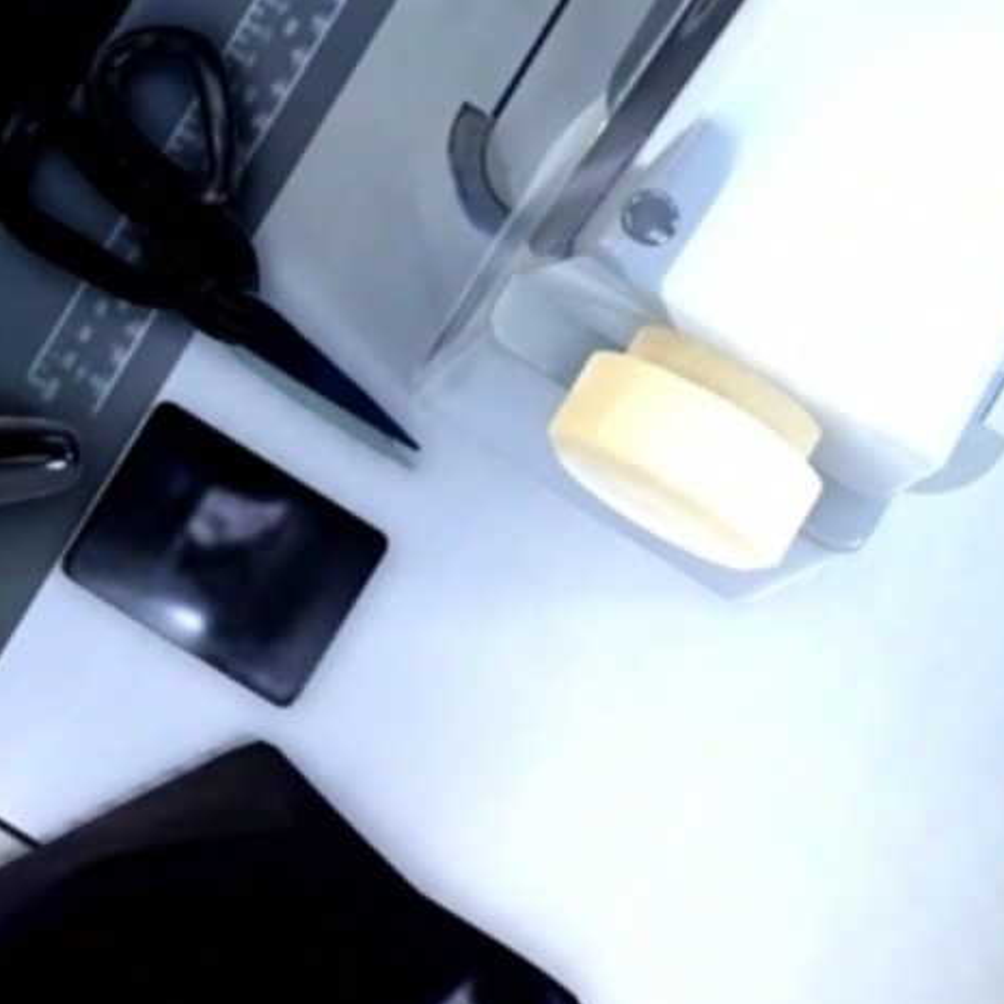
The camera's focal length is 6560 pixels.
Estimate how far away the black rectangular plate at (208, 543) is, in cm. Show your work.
True size ≈ 8.5 cm
Opposite edges: (108, 482), (341, 626)
Size in pixels = √((341 − 108)² + (626 − 482)²) = 274 px
Depth = focal length × true size ÷ size in pixels = 6560 × 8.5 ÷ 274 = 203.5 cm
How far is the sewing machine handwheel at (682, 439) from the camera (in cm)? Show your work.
True size ≈ 7.5 cm
Opposite edges: (579, 377), (806, 513)
Size in pixels = √((806 − 579)² + (513 − 377)²) = 265 px
Depth = focal length × true size ÷ size in pixels = 6560 × 7.5 ÷ 265 = 185.7 cm
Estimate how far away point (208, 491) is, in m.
2.036
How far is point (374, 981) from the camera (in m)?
2.006
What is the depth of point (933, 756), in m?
2.059
